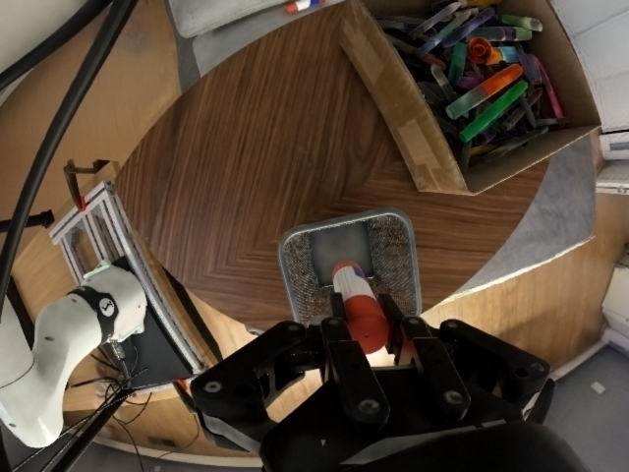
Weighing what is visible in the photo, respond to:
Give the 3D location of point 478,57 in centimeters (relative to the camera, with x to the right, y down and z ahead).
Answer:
(16.6, -18.0, 19.9)

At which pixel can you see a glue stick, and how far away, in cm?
[349,270], 20.6 cm

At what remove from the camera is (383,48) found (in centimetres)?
17.4

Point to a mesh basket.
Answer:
(332,232)

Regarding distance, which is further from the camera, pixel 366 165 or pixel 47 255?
pixel 47 255

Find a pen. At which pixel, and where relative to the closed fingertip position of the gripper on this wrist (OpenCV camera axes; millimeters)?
[461, 19], offset (119, -261, 17)

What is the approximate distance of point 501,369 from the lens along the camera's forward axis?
0.263 feet

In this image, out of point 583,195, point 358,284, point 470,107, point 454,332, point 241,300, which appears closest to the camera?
point 454,332

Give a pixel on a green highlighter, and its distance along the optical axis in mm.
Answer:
(467, 132), 208 mm

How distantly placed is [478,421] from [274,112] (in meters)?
0.305

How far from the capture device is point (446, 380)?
70mm

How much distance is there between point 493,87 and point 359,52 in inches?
5.34

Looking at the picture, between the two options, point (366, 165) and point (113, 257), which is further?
point (113, 257)

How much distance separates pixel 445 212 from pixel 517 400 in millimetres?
255

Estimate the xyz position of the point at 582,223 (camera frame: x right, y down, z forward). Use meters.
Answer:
(1.219, -0.056, 0.811)

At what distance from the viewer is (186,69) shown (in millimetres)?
720

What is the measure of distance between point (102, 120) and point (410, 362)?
1.855 meters

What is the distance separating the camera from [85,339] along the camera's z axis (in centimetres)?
31.5

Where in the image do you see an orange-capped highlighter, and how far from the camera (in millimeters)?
(482, 95), 196 millimeters

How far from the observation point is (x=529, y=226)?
2.565ft

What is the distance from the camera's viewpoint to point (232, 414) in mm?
67

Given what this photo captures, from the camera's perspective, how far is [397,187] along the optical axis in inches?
11.38
